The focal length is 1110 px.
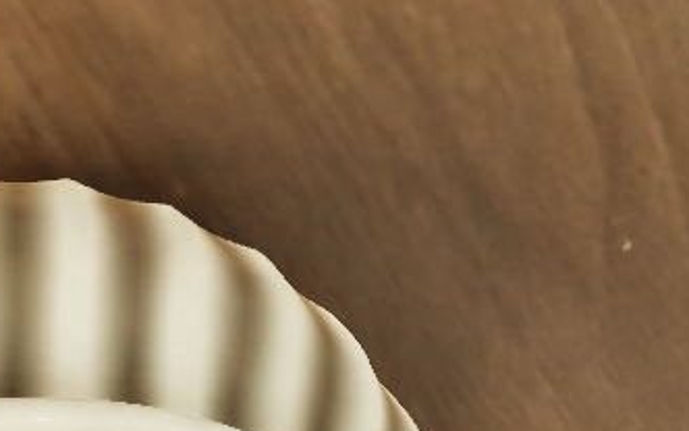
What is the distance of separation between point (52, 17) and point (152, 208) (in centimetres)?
3.9

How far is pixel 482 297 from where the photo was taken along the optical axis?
172mm

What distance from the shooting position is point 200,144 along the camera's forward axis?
15.5 cm

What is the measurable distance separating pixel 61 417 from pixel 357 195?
0.091 m

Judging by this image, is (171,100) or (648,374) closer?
(171,100)

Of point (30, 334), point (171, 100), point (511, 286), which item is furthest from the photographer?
point (511, 286)

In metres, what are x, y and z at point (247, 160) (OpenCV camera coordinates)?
(-0.014, -0.008, 0.157)

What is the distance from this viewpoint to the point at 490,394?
0.176 m

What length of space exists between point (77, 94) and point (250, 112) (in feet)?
0.076

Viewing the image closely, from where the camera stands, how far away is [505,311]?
0.174 meters

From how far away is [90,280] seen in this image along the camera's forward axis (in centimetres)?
9.7

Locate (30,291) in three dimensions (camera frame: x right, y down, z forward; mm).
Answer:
(-27, 6, 95)

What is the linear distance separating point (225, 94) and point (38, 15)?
0.026m

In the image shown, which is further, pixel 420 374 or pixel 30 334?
pixel 420 374

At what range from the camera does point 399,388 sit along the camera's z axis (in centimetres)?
17.1

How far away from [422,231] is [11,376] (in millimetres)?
88

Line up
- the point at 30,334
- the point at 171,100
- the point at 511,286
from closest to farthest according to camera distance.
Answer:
1. the point at 30,334
2. the point at 171,100
3. the point at 511,286

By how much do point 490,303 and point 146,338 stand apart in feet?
0.285

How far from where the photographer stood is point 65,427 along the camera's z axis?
0.076 metres

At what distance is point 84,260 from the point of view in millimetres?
99

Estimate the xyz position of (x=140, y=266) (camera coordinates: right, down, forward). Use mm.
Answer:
(-19, 5, 103)

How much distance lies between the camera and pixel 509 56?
6.52 inches

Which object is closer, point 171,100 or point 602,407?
point 171,100
